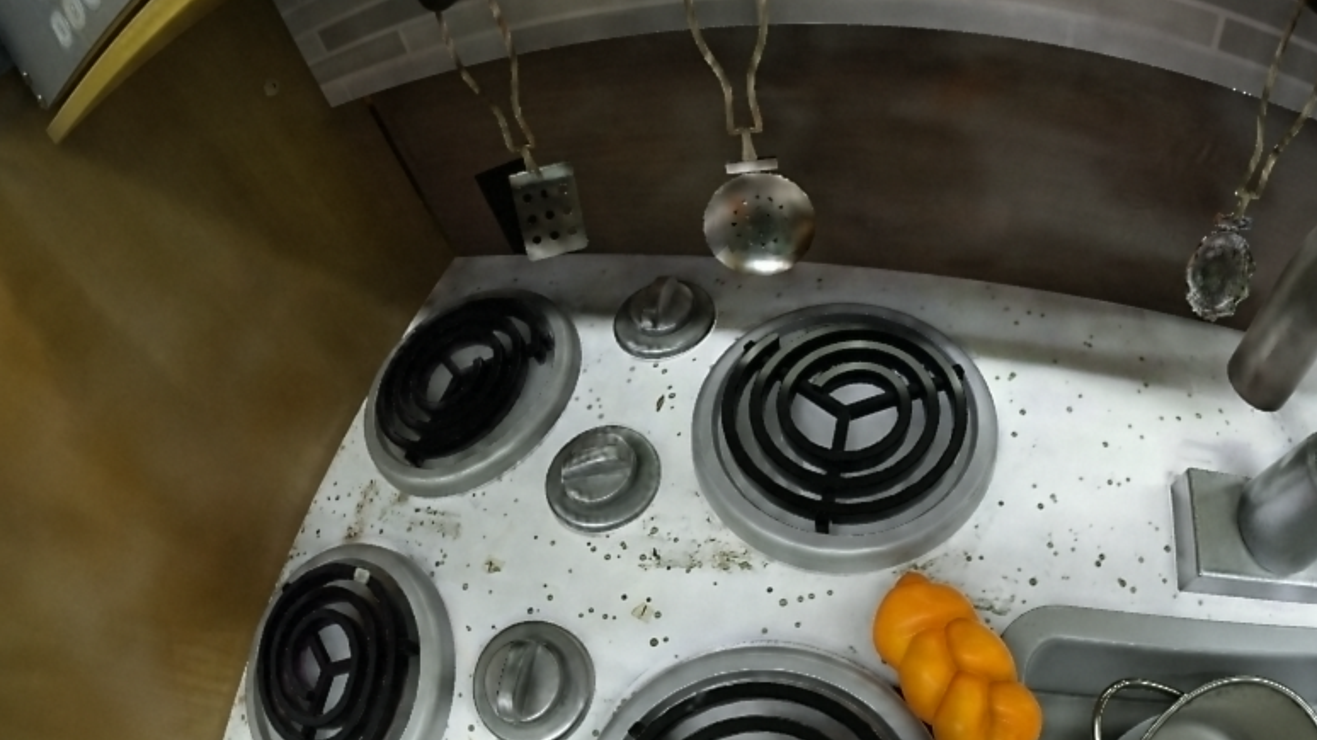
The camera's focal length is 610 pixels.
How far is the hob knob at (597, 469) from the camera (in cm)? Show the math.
Real span ≈ 3.2 cm
Edges: (561, 469), (635, 469)
Span in pixels = 635 - 561 = 74 px
Depth = focal length × real span / span in pixels = 610 × 3.2 / 74 = 26.4 cm
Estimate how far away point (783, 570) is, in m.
0.235
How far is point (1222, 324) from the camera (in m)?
0.262
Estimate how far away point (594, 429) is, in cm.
27.6
